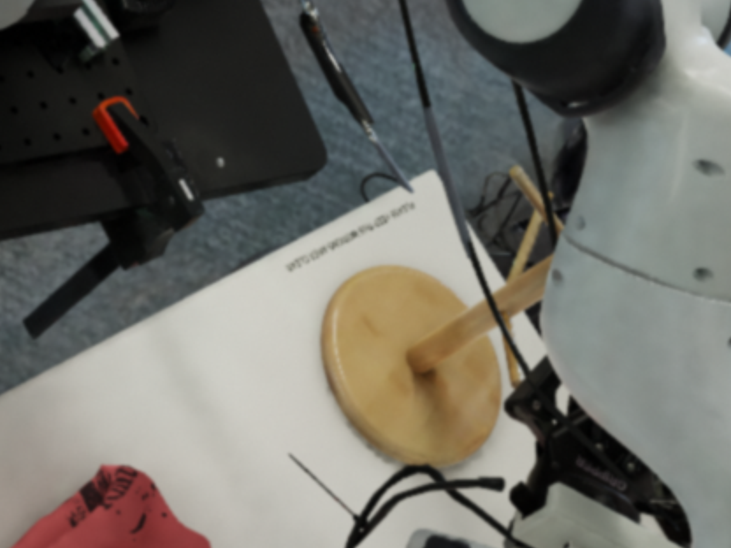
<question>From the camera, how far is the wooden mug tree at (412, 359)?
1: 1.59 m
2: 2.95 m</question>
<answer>1: 1.59 m</answer>
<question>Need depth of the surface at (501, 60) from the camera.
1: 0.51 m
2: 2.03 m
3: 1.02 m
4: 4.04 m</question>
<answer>3: 1.02 m</answer>
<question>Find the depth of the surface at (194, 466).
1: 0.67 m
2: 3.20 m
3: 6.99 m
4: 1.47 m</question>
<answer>4: 1.47 m</answer>
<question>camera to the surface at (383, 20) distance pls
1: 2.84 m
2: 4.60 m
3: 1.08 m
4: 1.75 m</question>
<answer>1: 2.84 m</answer>
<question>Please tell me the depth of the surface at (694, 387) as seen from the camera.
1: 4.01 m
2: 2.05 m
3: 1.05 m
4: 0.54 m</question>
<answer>3: 1.05 m</answer>
